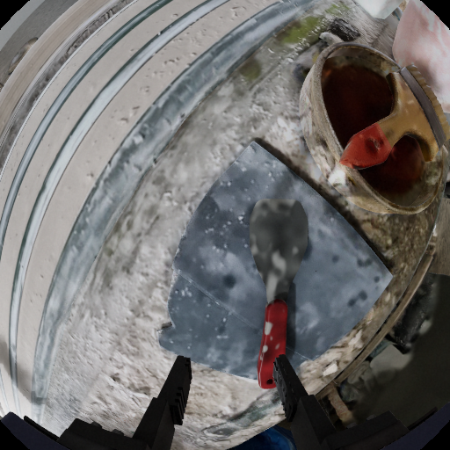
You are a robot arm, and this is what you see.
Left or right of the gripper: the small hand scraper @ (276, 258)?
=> right
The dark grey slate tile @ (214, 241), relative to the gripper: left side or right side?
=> left
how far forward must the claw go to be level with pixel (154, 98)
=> 58 millimetres
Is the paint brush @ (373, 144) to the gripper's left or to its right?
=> right
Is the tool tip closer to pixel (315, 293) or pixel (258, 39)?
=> pixel (315, 293)
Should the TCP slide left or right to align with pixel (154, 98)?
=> left
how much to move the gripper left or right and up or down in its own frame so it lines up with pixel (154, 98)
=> 66 millimetres left / 189 millimetres up
